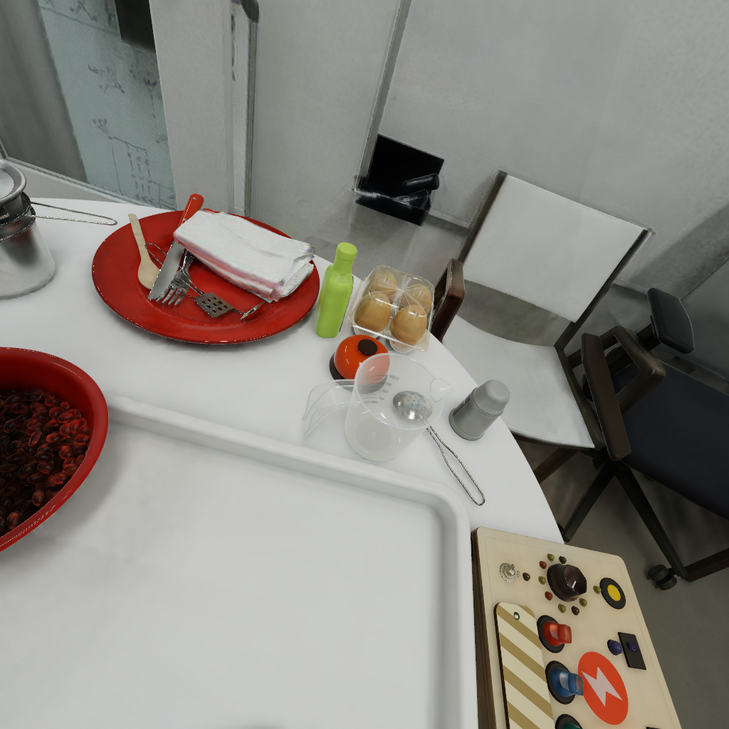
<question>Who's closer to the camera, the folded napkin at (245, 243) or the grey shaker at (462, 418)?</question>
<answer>the grey shaker</answer>
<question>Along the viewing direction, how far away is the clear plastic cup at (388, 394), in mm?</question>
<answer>~374 millimeters</answer>
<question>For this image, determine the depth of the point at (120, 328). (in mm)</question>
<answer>~373 millimeters</answer>
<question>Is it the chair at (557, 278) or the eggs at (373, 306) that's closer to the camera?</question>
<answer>the eggs</answer>
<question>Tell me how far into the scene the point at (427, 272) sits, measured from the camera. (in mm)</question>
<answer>~1288 millimeters</answer>
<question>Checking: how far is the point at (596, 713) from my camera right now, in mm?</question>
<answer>~244 millimeters</answer>
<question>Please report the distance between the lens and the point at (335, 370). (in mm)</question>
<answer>~402 millimeters</answer>
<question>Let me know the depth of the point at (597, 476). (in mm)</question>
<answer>~1190 millimeters</answer>
